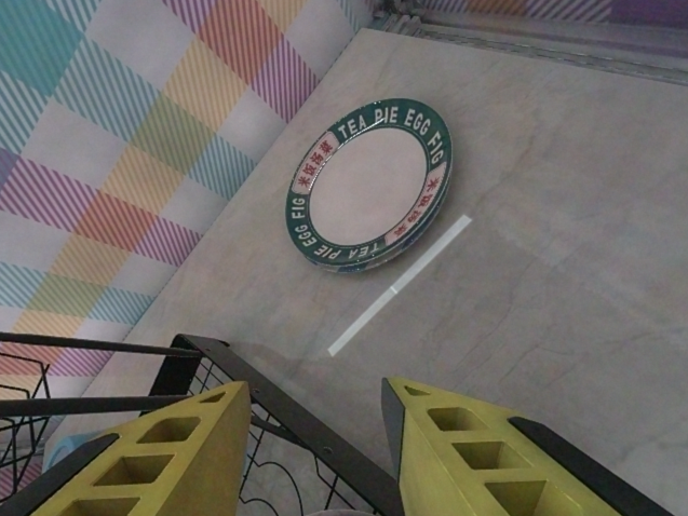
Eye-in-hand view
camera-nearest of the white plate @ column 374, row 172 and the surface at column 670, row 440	The surface at column 670, row 440.
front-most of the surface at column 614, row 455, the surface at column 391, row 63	The surface at column 614, row 455.
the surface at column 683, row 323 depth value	7in.
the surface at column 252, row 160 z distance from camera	20in.
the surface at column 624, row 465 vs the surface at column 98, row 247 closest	The surface at column 624, row 465.
